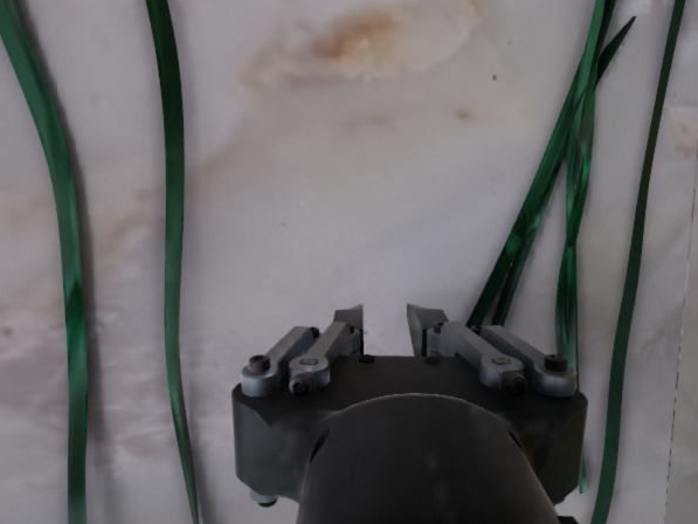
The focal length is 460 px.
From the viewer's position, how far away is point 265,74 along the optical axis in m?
0.236

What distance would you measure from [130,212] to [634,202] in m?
0.324

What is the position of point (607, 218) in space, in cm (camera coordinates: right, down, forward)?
(17.8, -3.0, 32.2)

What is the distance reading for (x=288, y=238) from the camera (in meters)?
0.252

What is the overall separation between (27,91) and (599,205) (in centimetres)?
33.3

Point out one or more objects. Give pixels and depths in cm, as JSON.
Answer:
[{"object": "green strip", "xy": [588, 125], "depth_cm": 29.9}]

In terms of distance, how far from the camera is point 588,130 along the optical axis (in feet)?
0.983

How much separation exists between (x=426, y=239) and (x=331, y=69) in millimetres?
109

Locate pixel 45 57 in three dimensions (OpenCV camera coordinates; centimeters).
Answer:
(-13.4, -9.0, 20.5)

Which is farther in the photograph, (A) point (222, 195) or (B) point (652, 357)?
(B) point (652, 357)

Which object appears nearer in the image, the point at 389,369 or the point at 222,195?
the point at 389,369

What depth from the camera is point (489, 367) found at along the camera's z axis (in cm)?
12.2

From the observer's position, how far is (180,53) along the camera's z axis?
0.729 feet

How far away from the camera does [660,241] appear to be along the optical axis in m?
0.341

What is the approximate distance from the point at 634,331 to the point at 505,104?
20.0 cm

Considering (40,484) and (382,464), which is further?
(40,484)

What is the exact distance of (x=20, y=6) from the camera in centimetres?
20.0

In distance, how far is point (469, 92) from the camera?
0.274 meters
